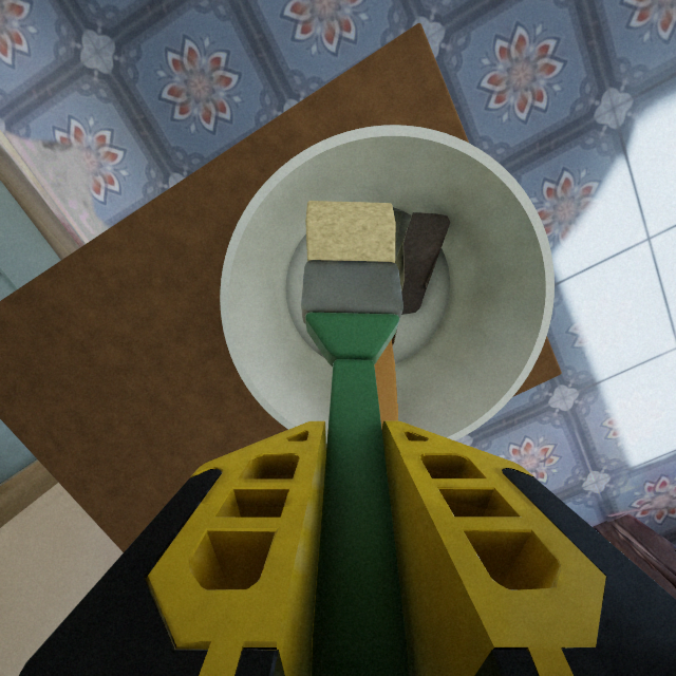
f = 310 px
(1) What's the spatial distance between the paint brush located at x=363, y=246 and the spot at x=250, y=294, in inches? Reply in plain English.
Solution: Going straight from the paint brush located at x=363, y=246 to the spot at x=250, y=294 covers 4.3 inches.
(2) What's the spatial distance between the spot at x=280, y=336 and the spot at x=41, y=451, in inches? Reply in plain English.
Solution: Going straight from the spot at x=280, y=336 to the spot at x=41, y=451 covers 13.4 inches.
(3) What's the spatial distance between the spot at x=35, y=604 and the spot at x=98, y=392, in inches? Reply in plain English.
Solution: Going straight from the spot at x=35, y=604 to the spot at x=98, y=392 covers 19.3 inches.
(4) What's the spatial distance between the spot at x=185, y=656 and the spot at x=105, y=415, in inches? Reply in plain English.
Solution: Going straight from the spot at x=185, y=656 to the spot at x=105, y=415 covers 16.0 inches.
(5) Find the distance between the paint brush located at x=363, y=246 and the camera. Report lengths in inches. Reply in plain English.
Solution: The range from the camera to the paint brush located at x=363, y=246 is 5.4 inches.
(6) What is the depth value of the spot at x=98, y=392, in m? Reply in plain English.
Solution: The spot at x=98, y=392 has a depth from the camera of 0.341 meters.
